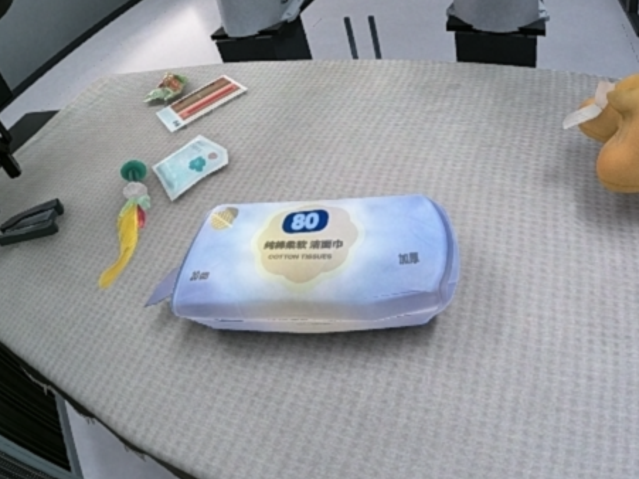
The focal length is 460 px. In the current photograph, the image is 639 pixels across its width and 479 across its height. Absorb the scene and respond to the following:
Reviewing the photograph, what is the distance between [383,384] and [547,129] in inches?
13.91

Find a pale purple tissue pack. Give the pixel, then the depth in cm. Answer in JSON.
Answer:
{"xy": [230, 250], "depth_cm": 35.7}

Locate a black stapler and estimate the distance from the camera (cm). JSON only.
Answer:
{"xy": [41, 227], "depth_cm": 54.3}

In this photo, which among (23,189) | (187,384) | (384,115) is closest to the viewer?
(187,384)

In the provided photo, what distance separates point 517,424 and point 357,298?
0.152 m

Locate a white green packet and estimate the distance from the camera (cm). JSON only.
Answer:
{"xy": [199, 155], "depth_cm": 57.3}

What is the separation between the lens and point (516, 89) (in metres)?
0.543

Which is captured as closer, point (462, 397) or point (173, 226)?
point (462, 397)

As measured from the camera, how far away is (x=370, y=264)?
31.8 cm

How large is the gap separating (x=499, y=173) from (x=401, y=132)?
0.136m

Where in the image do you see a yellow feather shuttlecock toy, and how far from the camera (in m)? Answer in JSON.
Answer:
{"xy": [129, 218], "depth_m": 0.526}

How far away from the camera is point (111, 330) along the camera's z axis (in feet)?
1.395

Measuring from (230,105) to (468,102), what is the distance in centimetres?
35.6

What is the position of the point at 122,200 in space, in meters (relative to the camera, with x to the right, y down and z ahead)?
(-0.264, -0.050, 0.571)

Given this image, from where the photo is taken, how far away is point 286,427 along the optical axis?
329 millimetres

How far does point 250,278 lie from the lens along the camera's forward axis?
334 millimetres

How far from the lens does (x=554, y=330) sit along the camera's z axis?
329 mm

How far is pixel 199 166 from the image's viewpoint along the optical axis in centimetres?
56.1

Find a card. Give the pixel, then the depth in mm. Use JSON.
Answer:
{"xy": [190, 109], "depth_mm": 686}

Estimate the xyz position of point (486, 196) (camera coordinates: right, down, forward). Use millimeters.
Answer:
(169, -41, 438)

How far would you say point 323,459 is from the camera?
12.05 inches

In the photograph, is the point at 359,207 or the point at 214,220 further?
the point at 214,220
